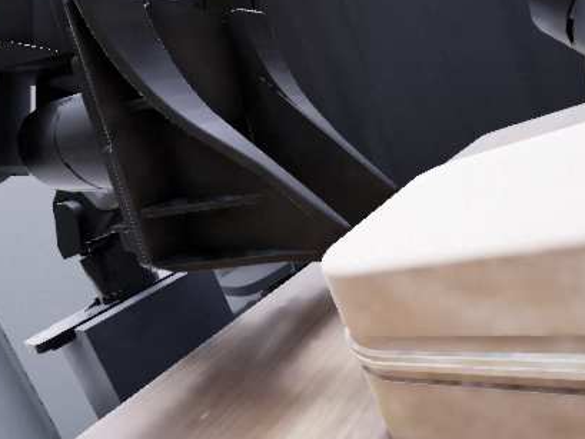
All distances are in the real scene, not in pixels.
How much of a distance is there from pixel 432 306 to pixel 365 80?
204.4 cm

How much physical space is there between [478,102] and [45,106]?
1733 mm

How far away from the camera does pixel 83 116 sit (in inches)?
7.11

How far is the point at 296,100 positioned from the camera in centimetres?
16.7

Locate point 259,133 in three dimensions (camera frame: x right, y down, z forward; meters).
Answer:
(-0.014, -0.045, 0.186)

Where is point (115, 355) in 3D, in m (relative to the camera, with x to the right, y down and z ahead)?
(-0.166, 0.129, 0.406)

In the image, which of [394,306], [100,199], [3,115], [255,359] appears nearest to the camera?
[394,306]

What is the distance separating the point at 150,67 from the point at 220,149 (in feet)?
0.121

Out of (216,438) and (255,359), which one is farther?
(255,359)

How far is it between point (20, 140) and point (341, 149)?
0.604ft

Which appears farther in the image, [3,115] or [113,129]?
[3,115]

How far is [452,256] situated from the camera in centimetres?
6.0

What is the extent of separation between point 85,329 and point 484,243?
0.415 meters

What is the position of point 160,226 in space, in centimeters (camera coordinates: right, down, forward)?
(-4.8, 0.1, 15.0)

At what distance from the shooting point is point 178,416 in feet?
0.505

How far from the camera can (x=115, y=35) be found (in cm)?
12.2

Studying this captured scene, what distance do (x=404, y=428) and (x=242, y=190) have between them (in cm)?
8.7

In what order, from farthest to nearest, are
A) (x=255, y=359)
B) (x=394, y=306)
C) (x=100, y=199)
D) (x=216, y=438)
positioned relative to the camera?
(x=100, y=199) > (x=255, y=359) > (x=216, y=438) > (x=394, y=306)

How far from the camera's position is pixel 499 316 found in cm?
5.8

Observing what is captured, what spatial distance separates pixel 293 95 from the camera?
0.169m

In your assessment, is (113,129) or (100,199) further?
(100,199)

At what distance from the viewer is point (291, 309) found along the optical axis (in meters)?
0.204

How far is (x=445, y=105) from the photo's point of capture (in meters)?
1.636
